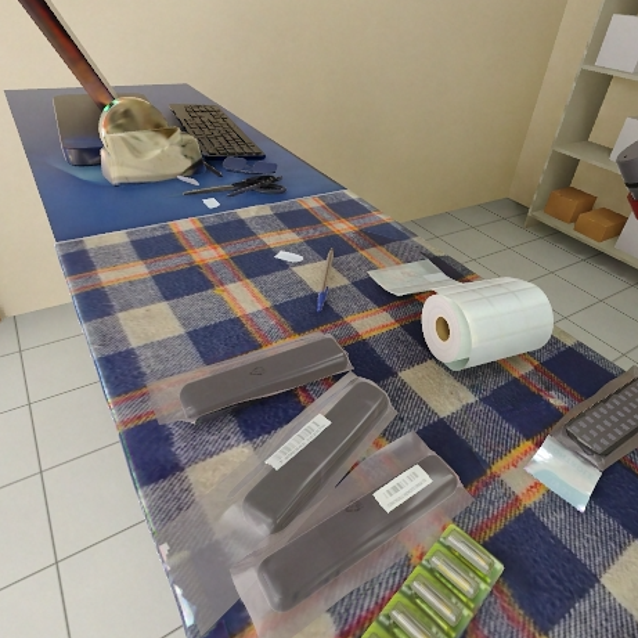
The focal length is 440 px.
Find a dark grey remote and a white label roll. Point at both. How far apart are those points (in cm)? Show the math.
Dark grey remote: at (220, 389), depth ≈ 41.5 cm
White label roll: at (457, 330), depth ≈ 45.6 cm
Offset across the image ≈ 24.0 cm
Depth offset = 45.6 - 41.5 = 4.1 cm
Distance = sqrt(offset across the image^2 + depth offset^2) = sqrt(24.0^2 + 4.1^2) = 24.3 cm
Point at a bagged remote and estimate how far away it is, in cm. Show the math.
Location: (280, 572)
Opposite edges: (249, 612), (444, 461)
Apparent span = sqrt((444 - 249)^2 + (612 - 461)^2) = 247 px
Physical span ≈ 18.3 cm
Distance = focal length * physical span / apparent span = 440 * 18.3 / 247 = 32.6 cm
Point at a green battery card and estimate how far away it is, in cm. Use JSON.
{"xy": [404, 635], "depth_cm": 29.1}
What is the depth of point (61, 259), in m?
0.605
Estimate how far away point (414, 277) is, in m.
0.638
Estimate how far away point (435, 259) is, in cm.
68.8
